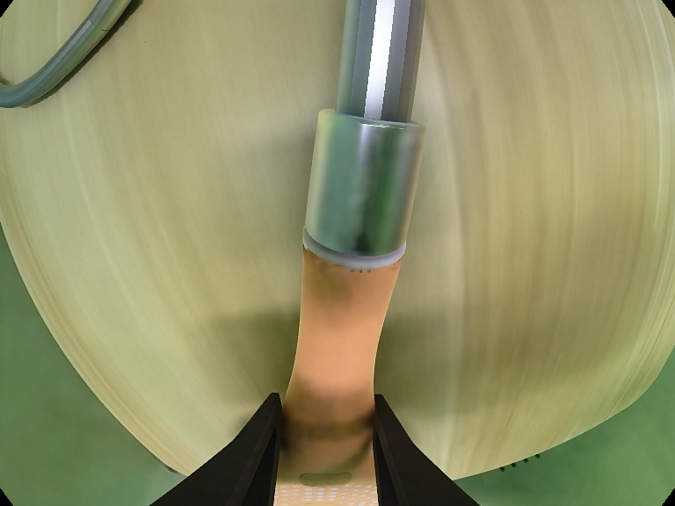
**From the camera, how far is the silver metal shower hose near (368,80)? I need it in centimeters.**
around 4 centimeters

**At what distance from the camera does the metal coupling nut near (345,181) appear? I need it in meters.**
around 0.05 meters

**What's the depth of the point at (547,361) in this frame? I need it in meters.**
around 0.13 meters

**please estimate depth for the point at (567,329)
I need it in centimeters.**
around 12 centimeters

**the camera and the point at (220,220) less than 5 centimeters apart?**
no

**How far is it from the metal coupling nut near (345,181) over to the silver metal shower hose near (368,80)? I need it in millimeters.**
around 18 millimeters

